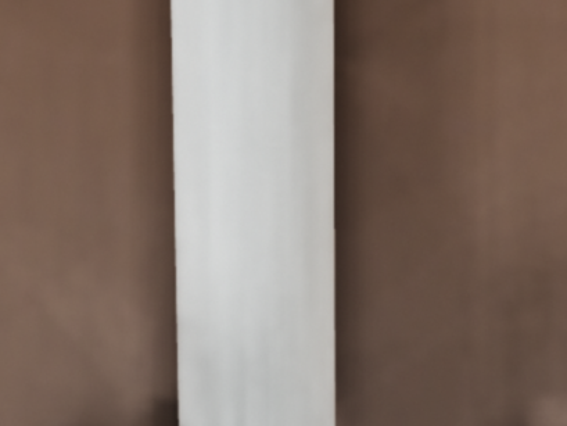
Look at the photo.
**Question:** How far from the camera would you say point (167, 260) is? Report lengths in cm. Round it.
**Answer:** Approximately 10 cm

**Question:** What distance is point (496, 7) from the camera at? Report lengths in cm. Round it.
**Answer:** Approximately 10 cm

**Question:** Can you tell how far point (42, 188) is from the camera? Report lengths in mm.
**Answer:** Approximately 103 mm

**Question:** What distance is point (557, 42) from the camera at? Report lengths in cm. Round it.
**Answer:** Approximately 10 cm

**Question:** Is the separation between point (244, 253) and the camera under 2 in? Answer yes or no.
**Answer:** No

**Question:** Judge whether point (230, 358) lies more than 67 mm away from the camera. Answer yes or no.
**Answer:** Yes

